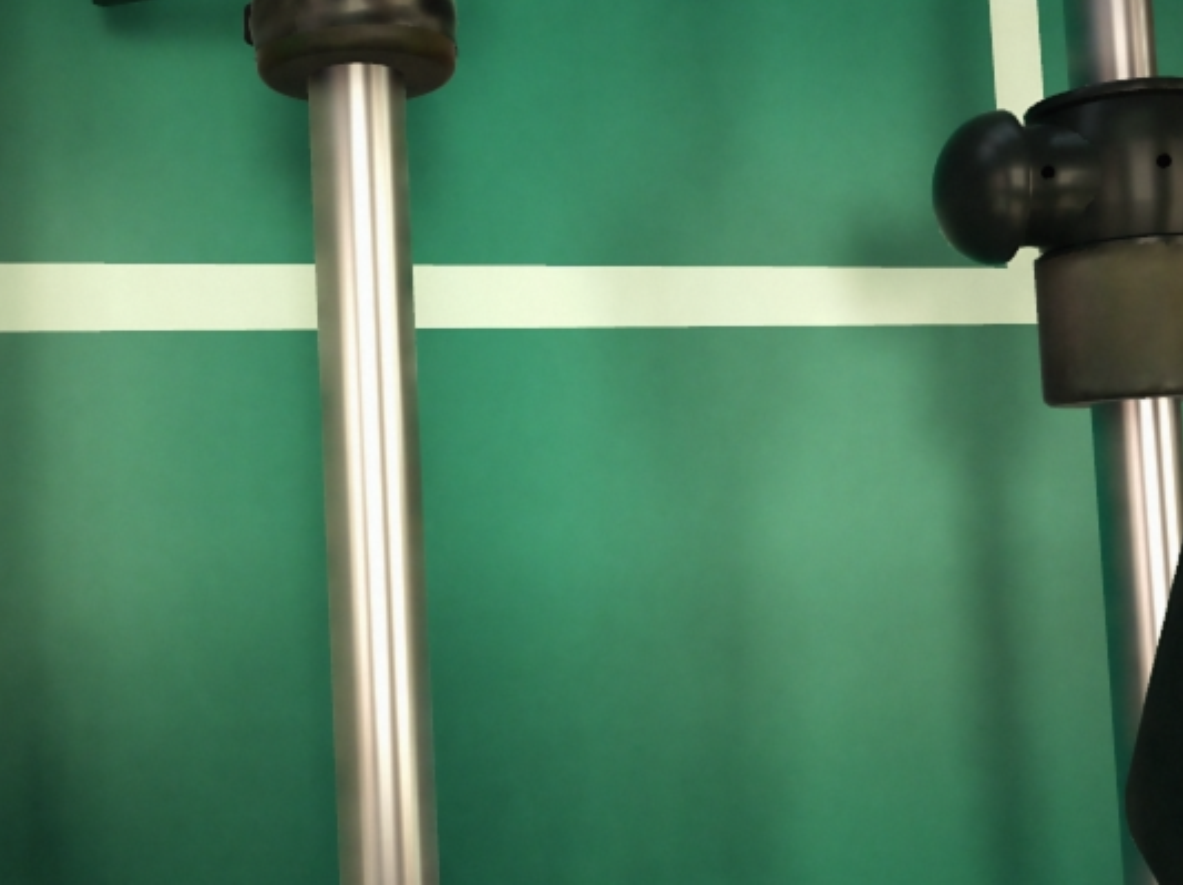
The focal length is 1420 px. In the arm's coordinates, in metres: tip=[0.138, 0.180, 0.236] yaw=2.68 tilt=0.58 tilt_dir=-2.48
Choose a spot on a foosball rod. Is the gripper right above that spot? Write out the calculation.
Foosball rod: pixel (365, 424)
Where the gripper would land: (158, 538)
Error right in the image ≈ 0.027 m
Error up in the image ≈ 0.018 m
Image right, in the arm's axes = (cos(yaw), sin(yaw)) = (cos(2.68), sin(2.68)) = (-0.895, 0.445)
Image up, in the arm's axes = (-sin(yaw), cos(yaw)) = (-0.445, -0.895)
Move = error right · image right + error up · image up = 0.027 · (-0.895, 0.445) + 0.018 · (-0.445, -0.895) = (-0.032, -0.004) m
Target = tip + move = (0.138, 0.180) + (-0.032, -0.004) = (0.106, 0.176) m
Distance to move = √((-0.032)² + (-0.004)²) = 0.032 m
Lined up (within 0.02 m)? 0.032 ≥ 0.02, so no
